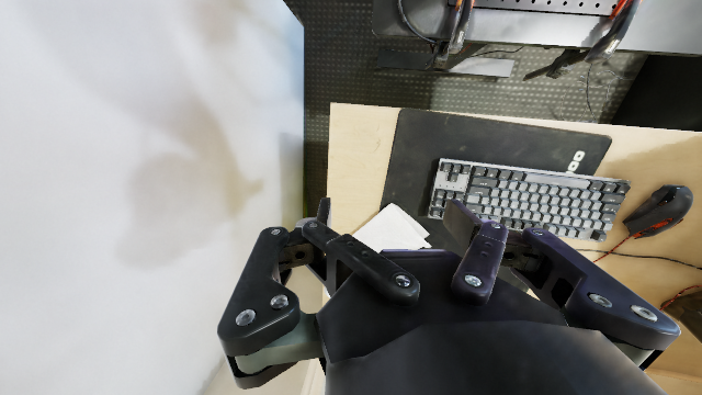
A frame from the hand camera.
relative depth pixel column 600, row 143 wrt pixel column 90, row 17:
0.081 m.
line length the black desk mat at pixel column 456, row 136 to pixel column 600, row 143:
0.261 m.
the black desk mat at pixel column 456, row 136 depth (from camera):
0.436 m.
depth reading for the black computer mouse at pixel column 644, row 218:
0.418 m.
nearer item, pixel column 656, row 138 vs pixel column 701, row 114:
Pixel column 656, row 138.
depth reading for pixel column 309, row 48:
1.097 m.
